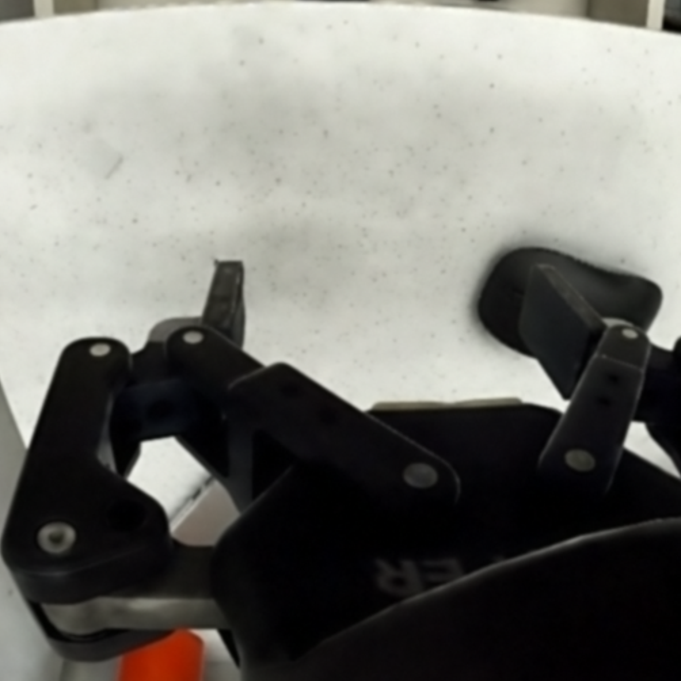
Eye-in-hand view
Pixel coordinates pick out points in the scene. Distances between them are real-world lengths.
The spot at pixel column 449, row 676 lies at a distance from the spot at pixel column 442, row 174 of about 247 millimeters.
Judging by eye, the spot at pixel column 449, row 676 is 41 millimeters from the camera.
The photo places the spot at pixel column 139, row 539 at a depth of 71 millimeters.
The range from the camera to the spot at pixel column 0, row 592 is 405 millimeters.
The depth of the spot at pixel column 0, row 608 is 401 millimeters.
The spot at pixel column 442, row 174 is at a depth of 261 millimeters.
